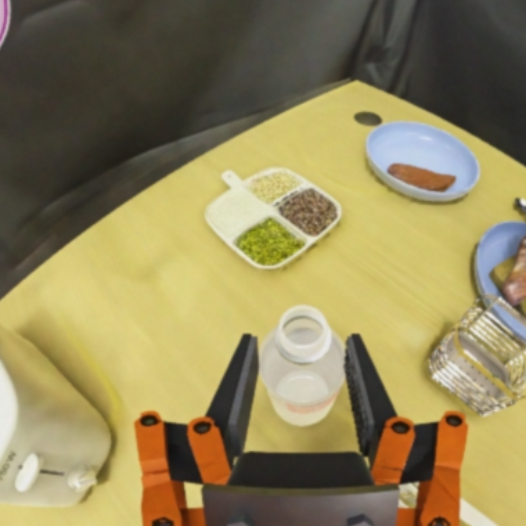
<question>Based on this wrist cam shot, is the white divided dish located at (273, 209) left of where the TCP is now? Format: JSON</question>
<answer>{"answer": true}</answer>
<question>How much lateral travel brings the tool tip in line with the bottle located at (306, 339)? Give it in millimetres. Format: JSON Positive means right.</question>
<answer>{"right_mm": 4}</answer>
<question>The metal wire basket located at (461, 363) sits on which side of the fingers, left or right? Format: JSON</question>
<answer>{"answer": "right"}</answer>
<question>is pixel (93, 366) more right than the gripper fingers
Format: JSON</question>
<answer>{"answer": false}</answer>
<question>In this wrist-cam shot, is pixel (80, 464) right of the fingers? Format: JSON</question>
<answer>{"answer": false}</answer>
<question>How far forward is the white divided dish located at (273, 209), measured from the fingertips along where the gripper points? Give it in millimetres. Format: JSON</question>
<answer>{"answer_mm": 323}</answer>
<question>Which horizontal and vertical shift centers the end effector on pixel (204, 399)? Give it in millimetres. Format: JSON Positive means right and down.</question>
<answer>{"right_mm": -107, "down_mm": 150}</answer>
